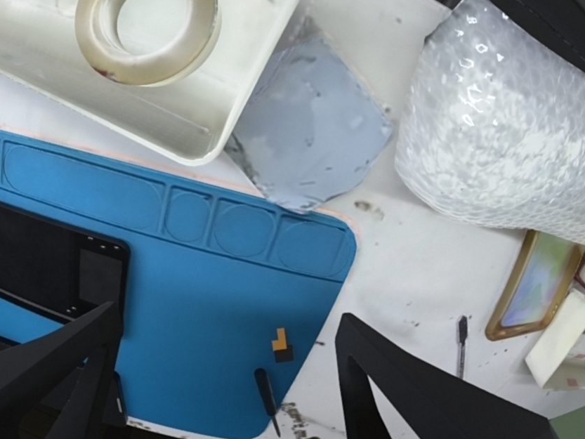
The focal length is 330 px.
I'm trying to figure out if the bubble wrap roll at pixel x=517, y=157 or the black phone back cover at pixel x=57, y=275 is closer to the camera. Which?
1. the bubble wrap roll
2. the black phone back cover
1

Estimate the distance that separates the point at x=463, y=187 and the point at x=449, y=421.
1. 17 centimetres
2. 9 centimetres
2

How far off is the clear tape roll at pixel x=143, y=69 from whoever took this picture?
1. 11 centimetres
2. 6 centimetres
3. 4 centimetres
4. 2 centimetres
1

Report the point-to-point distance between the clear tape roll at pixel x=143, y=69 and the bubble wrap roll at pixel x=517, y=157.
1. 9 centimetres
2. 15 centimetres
2

